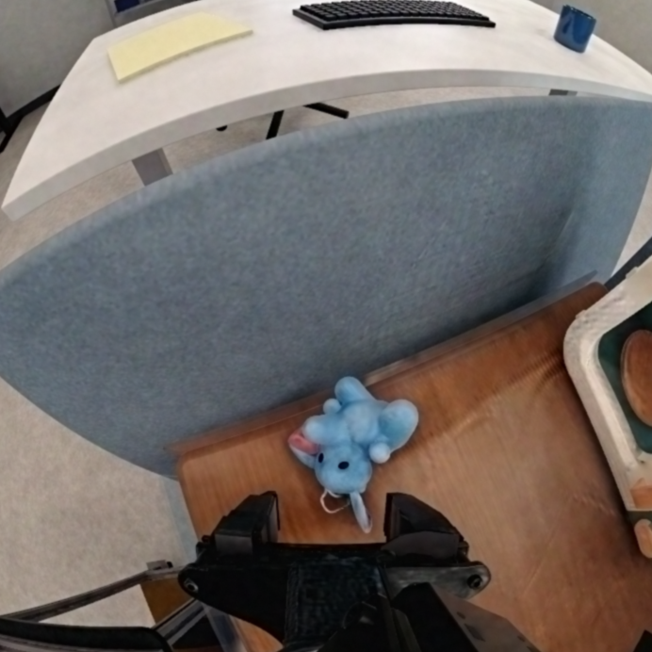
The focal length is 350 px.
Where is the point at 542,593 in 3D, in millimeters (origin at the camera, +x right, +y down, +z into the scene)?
(146, 184, 153)

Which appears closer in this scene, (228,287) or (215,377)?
(228,287)

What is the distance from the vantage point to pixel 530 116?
150mm

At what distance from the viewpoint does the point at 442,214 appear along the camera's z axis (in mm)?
179

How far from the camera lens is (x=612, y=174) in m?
0.22

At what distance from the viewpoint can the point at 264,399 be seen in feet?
0.78

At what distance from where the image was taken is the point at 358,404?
190 millimetres

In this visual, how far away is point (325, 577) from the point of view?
0.08 meters

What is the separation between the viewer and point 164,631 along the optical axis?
0.670 feet

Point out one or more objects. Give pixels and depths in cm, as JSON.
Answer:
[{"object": "blue elephant", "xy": [377, 428], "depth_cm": 17.8}, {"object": "blue mug", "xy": [575, 27], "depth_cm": 38.2}, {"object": "computer keyboard", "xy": [429, 13], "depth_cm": 39.3}]

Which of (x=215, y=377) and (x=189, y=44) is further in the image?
(x=189, y=44)

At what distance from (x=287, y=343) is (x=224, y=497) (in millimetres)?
106

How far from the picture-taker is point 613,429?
0.568 feet

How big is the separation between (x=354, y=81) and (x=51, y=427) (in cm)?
121.2

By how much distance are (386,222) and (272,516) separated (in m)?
0.15

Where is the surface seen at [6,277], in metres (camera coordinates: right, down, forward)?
(-0.135, -0.019, 0.101)

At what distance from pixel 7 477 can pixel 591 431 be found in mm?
1480

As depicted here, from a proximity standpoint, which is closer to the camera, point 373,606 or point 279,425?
point 373,606
